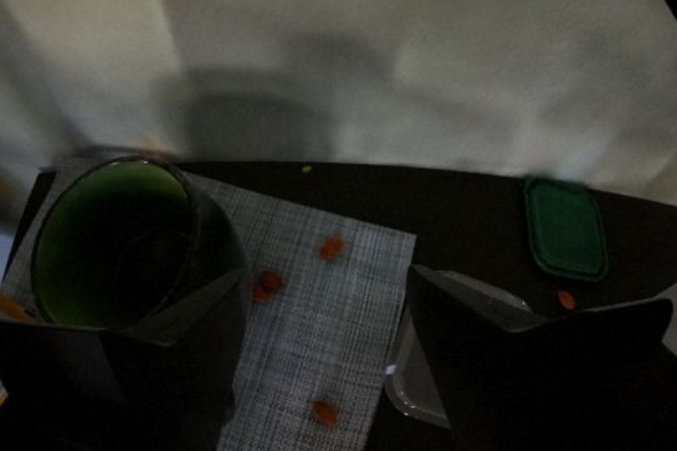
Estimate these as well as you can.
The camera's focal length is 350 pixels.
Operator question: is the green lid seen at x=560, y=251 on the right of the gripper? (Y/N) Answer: Y
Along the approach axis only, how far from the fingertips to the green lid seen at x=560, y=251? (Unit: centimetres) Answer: 11.2 centimetres
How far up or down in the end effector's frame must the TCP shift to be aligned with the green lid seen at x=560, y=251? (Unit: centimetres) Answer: 3.8 centimetres down
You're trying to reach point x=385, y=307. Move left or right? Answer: Right
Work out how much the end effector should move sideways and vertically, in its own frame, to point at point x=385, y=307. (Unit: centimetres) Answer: 4.6 centimetres right, then 6.8 centimetres down
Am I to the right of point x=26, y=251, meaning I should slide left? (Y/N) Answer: Y
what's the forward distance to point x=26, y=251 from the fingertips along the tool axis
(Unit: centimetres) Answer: 13.0 centimetres
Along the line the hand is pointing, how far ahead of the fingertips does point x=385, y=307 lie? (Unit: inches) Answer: 3.6 inches
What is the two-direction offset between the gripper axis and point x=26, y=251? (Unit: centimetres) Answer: 25.8 centimetres left, then 4.5 centimetres down
